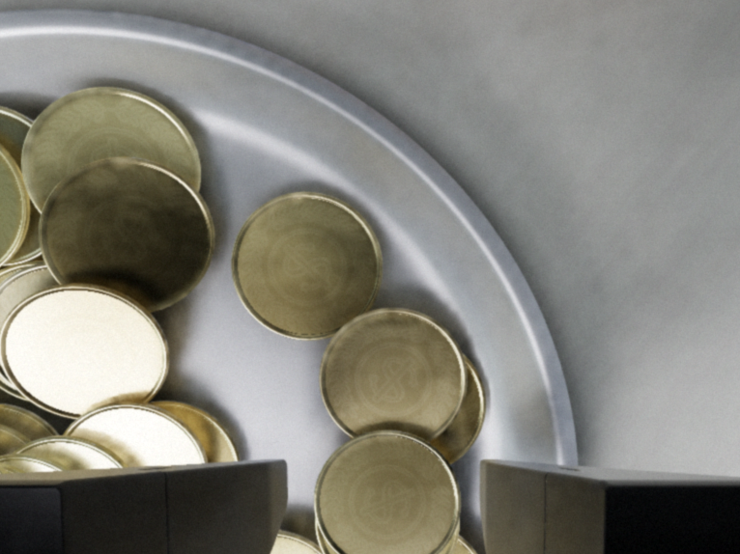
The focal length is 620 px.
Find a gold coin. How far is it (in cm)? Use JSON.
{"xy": [93, 328], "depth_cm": 13.2}
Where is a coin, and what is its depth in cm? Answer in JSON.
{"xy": [118, 222], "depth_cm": 13.1}
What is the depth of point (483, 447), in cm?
15.0
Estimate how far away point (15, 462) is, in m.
0.135
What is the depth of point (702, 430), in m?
0.154
